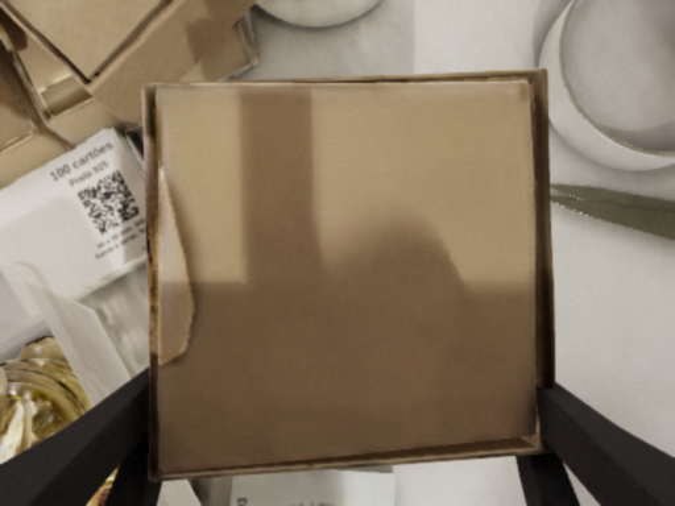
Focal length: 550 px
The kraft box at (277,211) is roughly 81 mm across.
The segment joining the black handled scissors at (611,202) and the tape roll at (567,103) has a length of 46 mm.
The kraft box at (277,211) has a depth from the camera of 110 mm.
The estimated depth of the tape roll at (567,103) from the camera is 213 mm.
